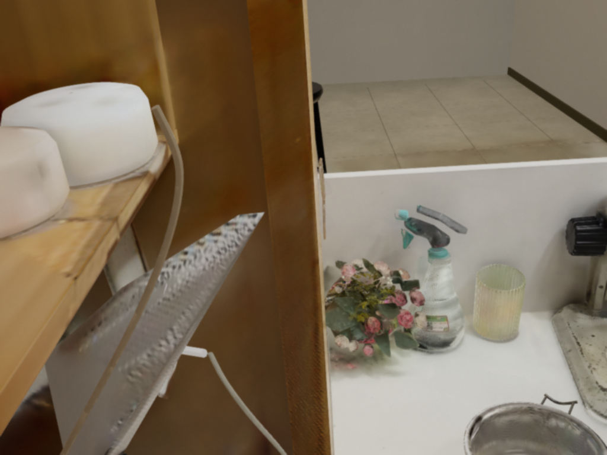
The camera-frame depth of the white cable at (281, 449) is 0.458 metres.
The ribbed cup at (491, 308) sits 0.821 metres from the camera.
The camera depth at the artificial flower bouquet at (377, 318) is 0.801 metres.
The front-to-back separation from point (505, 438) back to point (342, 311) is 0.190 metres.
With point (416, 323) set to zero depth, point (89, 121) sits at -0.503 metres.
